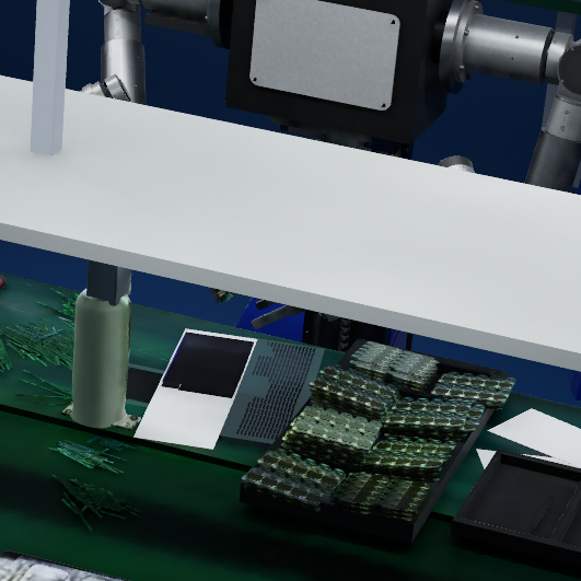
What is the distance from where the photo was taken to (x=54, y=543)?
2798mm

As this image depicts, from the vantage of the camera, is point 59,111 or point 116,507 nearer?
point 59,111

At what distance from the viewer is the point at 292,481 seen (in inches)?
114.54

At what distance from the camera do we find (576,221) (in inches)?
105.30

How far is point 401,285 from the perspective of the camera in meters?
2.45

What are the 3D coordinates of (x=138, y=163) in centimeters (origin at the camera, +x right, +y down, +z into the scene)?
(-18.1, -15.1, 272.1)

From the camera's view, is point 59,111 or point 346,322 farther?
point 346,322

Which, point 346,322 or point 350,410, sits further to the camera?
point 346,322

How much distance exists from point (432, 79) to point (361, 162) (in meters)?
0.56

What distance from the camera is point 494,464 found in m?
3.02

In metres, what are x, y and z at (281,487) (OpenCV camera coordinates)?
(-0.011, 0.249, 2.889)

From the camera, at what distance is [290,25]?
327.4 centimetres

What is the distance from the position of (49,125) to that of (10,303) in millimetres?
754

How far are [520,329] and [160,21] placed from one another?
119.9 cm

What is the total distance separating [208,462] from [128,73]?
68.6 centimetres

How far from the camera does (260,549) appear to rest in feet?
9.28

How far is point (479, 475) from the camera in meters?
3.04

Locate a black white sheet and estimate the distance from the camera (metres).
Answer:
(198, 410), 3.136 metres
